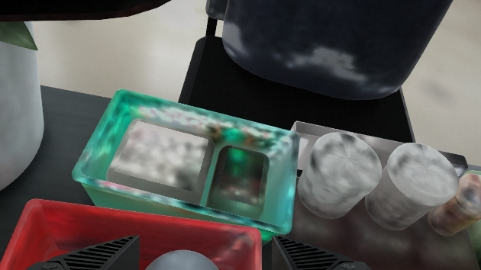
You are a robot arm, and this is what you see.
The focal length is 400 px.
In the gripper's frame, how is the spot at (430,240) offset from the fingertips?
6.7 inches right, then 0.6 inches down, then 4.6 inches forward
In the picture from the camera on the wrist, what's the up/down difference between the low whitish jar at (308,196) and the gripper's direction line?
0.8 inches up
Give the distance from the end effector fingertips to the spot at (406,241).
7.4 inches
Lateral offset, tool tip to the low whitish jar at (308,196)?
2.8 inches right
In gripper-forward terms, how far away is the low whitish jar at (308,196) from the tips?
4.1 inches
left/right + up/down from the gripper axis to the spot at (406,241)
5.8 inches right, then 0.6 inches down
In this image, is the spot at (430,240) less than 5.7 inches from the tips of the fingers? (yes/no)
No
